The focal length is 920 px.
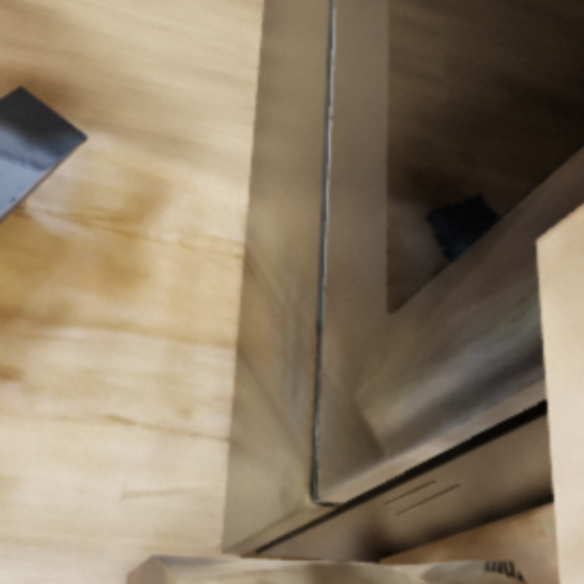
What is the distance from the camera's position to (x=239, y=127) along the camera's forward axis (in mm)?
1079

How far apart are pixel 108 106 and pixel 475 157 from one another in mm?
629

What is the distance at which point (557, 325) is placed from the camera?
24.2 centimetres

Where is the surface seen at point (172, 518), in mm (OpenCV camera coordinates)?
(-109, 213, 885)

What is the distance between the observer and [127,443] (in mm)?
899

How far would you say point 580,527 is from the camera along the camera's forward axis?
0.710ft

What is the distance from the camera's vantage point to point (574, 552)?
217 millimetres

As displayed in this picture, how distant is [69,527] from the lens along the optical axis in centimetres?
85.4

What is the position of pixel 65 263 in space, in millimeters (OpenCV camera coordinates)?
(-223, -29, 949)

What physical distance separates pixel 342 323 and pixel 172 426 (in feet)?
1.030

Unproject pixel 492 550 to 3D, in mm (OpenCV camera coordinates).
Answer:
(144, 184, 644)

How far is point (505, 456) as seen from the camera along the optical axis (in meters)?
0.522

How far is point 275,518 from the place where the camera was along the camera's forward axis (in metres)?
0.736

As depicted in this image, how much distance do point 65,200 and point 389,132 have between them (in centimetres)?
45.1

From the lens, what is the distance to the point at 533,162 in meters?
0.433
